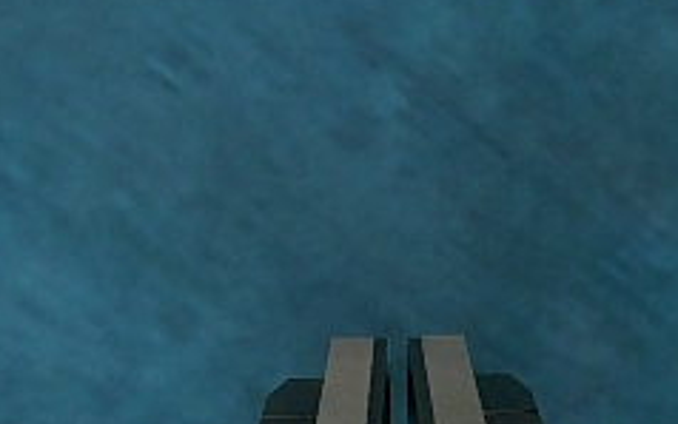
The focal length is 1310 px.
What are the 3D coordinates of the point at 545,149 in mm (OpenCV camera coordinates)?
(26, -8, 167)

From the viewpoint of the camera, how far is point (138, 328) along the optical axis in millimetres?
178

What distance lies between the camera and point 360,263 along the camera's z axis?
0.17m

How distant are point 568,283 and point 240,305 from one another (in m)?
0.04

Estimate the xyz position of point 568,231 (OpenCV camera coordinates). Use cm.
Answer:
(3.0, 0.3, 17.2)

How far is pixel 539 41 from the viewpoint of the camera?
6.36 inches

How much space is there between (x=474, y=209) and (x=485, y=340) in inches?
0.77

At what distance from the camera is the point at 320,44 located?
0.532 feet

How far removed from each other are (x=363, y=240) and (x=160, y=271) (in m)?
0.03

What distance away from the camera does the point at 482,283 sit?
0.17 meters

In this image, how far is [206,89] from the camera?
165 mm

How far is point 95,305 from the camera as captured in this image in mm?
177

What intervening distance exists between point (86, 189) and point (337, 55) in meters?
0.04

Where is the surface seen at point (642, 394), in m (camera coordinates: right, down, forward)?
(0.042, 0.025, 0.181)

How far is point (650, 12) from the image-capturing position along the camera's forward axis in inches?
6.29

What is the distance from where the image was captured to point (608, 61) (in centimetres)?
16.2
